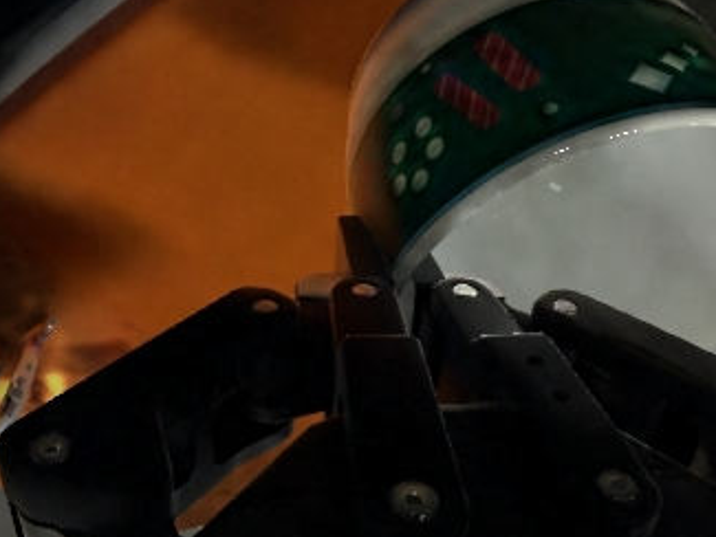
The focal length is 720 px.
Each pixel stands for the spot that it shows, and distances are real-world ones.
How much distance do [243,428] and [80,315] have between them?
0.285 metres

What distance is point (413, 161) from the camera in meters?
0.146

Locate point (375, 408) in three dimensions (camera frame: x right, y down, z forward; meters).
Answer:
(0.002, 0.018, 0.090)

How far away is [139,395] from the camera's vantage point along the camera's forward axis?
0.094 metres

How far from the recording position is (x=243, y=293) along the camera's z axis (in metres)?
0.123

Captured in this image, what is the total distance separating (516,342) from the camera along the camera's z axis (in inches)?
4.24

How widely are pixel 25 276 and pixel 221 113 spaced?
0.502 feet

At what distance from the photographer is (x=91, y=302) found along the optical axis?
36.9 cm

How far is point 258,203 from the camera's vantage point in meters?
0.323

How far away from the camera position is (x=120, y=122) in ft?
0.926

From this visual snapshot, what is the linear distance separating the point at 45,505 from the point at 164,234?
0.265 m

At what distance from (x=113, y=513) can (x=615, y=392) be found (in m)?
0.094

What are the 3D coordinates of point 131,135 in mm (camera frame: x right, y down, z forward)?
(-95, -57, 288)

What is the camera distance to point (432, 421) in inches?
3.49

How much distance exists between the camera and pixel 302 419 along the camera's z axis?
1.551ft

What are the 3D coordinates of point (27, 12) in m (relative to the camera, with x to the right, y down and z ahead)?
(-0.188, -0.150, 0.365)
